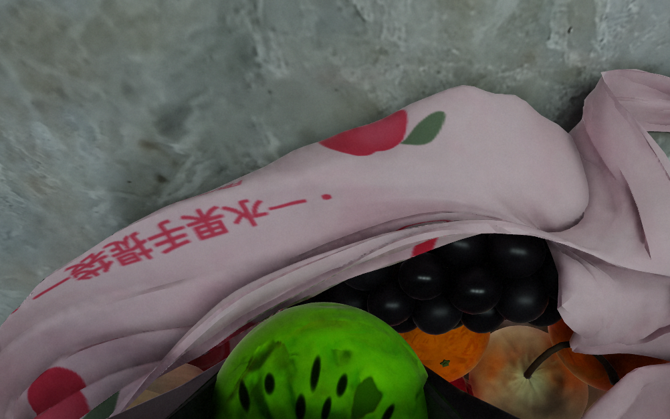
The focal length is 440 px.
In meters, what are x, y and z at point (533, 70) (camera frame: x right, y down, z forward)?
(0.084, -0.058, 0.185)

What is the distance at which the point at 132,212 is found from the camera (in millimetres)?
213

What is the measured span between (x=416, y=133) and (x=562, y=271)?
7.4 cm

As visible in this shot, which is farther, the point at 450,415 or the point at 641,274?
the point at 641,274

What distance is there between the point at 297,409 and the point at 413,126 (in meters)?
0.104

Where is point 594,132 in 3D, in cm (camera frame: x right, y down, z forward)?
(9.8, -2.9, 16.5)

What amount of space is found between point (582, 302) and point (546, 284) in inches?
0.64

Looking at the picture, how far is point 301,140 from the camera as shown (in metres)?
0.197

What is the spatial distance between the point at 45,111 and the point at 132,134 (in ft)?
0.112

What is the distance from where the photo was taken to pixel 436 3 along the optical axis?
167 millimetres

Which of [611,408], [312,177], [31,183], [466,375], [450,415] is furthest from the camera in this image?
[466,375]

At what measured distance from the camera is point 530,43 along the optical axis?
0.178 meters

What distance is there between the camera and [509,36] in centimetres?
17.6

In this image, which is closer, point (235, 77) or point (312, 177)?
point (312, 177)

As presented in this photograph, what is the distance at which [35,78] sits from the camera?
174mm

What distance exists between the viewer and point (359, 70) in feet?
0.592

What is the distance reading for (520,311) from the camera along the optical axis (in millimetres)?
171

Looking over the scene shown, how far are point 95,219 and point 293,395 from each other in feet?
0.520

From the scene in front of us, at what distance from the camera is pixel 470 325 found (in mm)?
187

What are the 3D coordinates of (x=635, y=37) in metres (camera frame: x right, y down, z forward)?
(0.123, -0.070, 0.180)

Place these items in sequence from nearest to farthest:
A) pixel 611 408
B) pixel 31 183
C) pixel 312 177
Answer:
pixel 312 177, pixel 611 408, pixel 31 183

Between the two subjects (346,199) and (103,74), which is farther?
(103,74)

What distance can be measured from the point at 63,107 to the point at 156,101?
0.123 feet
